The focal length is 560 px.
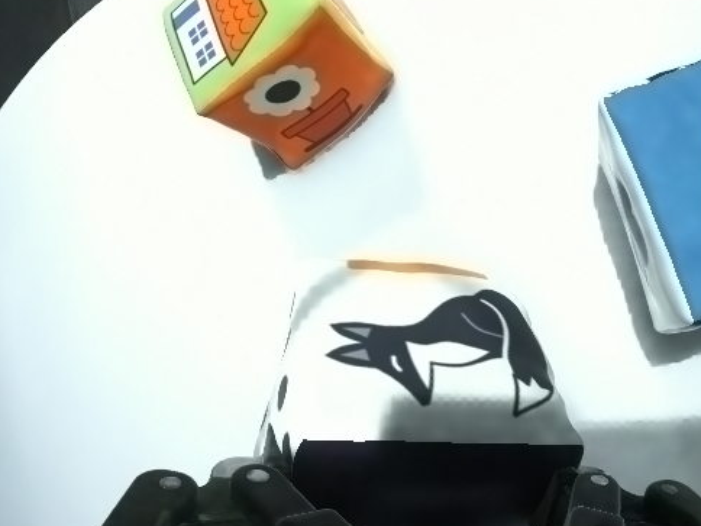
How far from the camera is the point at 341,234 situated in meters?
0.293

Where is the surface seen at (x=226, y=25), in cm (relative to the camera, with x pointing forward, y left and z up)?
(23.8, 5.5, 11.0)

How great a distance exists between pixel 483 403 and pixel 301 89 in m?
0.178

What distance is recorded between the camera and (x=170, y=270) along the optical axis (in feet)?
1.126

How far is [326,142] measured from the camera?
0.969 feet

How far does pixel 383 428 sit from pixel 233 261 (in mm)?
218

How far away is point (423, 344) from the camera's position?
148 millimetres

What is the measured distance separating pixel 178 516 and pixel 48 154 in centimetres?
42.2

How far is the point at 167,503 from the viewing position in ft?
0.318

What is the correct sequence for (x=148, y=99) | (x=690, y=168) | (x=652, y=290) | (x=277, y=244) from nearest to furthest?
1. (x=690, y=168)
2. (x=652, y=290)
3. (x=277, y=244)
4. (x=148, y=99)

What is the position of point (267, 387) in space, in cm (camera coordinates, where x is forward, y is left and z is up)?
(30.2, 4.6, -6.9)

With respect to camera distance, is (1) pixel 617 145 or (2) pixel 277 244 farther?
(2) pixel 277 244

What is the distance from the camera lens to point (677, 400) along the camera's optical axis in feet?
0.694

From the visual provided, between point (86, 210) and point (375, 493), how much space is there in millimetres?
349

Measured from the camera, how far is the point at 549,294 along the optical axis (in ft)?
0.797

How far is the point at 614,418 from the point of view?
0.731 feet

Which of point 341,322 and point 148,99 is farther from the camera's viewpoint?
point 148,99
